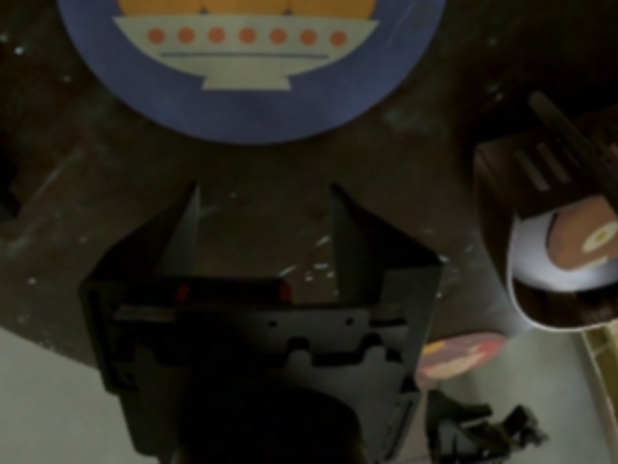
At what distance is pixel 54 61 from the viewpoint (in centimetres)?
15.0

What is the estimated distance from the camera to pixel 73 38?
0.141 meters

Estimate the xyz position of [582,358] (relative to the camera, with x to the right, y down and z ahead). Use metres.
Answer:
(1.064, 0.530, 1.379)

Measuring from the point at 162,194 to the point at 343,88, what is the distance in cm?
11.3

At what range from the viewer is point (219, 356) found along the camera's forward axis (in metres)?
0.104

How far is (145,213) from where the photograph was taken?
0.230 metres

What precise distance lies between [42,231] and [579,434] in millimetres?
1757

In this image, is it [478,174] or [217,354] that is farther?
[478,174]

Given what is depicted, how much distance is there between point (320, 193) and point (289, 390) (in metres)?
0.138

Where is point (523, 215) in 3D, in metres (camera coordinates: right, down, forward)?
(0.084, -0.003, 0.152)

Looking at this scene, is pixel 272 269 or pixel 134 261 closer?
pixel 134 261

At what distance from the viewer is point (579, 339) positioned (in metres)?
1.423

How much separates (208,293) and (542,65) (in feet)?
0.619

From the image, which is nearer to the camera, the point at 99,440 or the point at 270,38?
the point at 270,38

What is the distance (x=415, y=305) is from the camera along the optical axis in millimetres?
133

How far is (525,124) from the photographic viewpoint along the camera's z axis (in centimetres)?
21.0

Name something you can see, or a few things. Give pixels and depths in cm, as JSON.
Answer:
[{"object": "dark brown rack", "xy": [539, 162], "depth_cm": 16.5}]

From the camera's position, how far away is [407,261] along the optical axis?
0.128m
